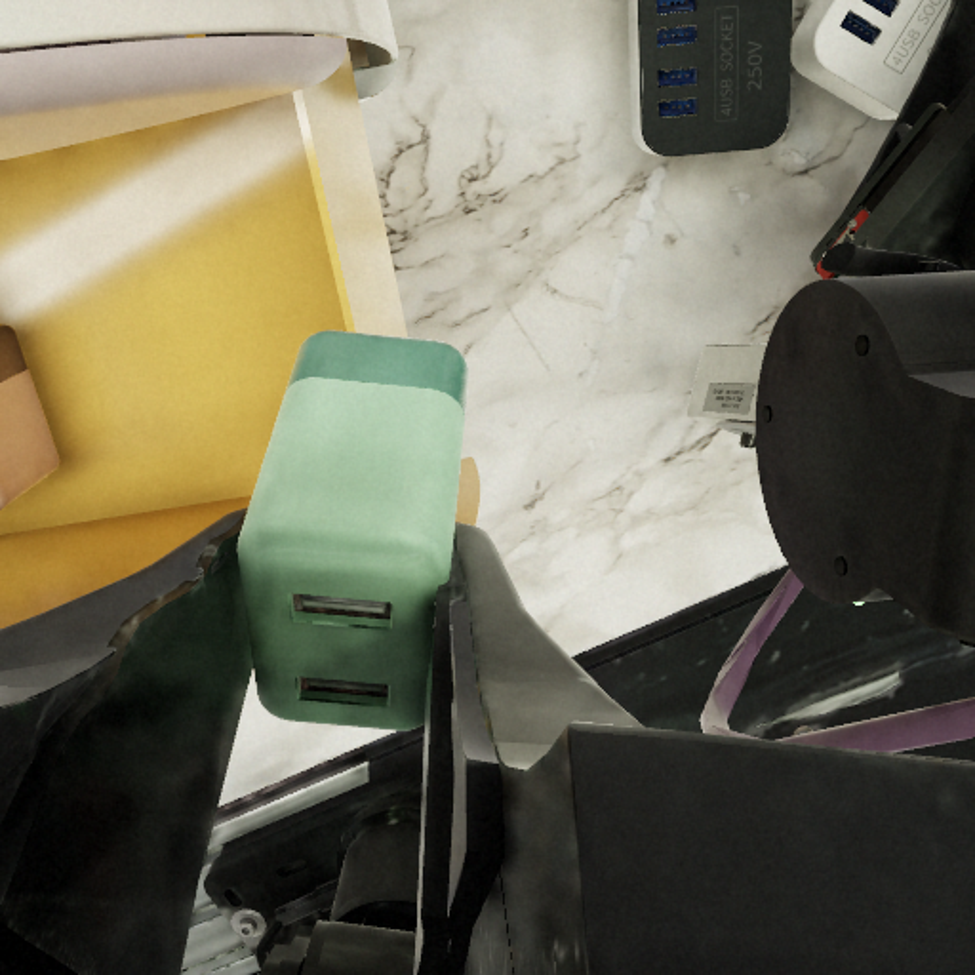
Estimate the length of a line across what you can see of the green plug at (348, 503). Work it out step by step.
Physical size ≈ 5.7 cm
Endpoints: (327, 723), (366, 333)
Size in the image = √((366 - 327)² + (723 - 333)²) = 392 px
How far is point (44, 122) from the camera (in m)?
0.15
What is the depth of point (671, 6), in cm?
30.7
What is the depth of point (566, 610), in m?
0.42
